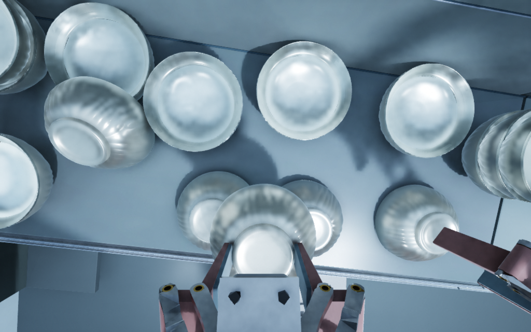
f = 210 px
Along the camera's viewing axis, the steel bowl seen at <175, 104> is 27.3 centimeters out.
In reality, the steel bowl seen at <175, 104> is 11.7 centimeters wide.
